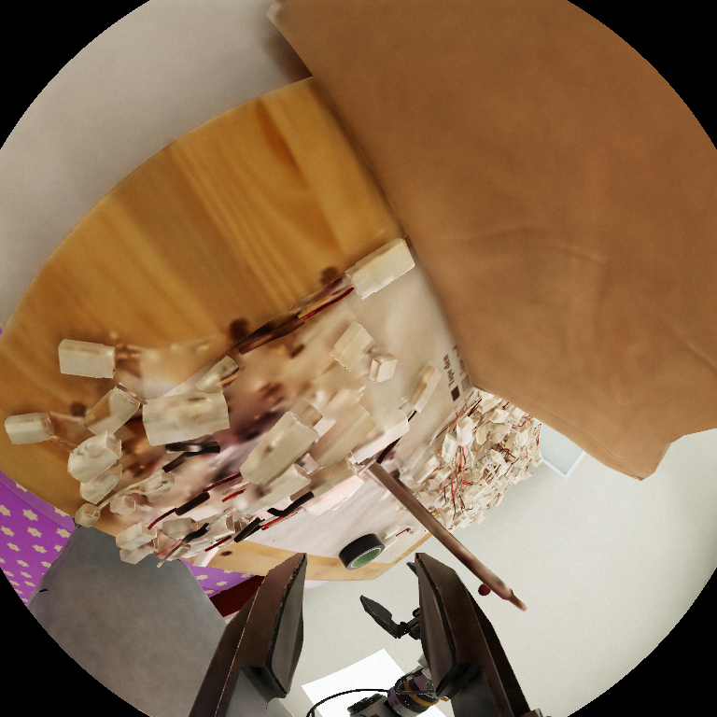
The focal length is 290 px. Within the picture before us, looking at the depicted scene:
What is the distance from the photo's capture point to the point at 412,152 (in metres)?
0.089

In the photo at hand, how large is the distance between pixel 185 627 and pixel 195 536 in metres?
0.139

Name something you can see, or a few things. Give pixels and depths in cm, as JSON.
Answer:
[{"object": "black tape roll", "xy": [350, 556], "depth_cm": 25.9}]

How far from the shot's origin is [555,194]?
2.83 inches

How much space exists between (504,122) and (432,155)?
3.2 centimetres

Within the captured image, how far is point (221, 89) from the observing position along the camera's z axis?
0.072m

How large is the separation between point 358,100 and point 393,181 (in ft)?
0.132

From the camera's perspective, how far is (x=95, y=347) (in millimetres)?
72

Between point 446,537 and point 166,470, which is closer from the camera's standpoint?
point 166,470

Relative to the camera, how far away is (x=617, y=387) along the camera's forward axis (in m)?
0.095

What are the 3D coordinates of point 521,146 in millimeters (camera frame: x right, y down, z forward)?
(54, -71, 65)

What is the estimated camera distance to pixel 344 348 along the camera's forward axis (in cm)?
12.5

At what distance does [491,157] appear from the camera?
7.7 centimetres

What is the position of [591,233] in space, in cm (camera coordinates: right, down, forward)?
(8.2, -4.4, 7.1)

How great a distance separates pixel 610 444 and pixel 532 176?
0.531 ft

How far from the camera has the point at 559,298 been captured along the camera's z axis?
4.34 inches

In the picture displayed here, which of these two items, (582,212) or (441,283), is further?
(441,283)

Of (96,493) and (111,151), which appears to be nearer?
(111,151)
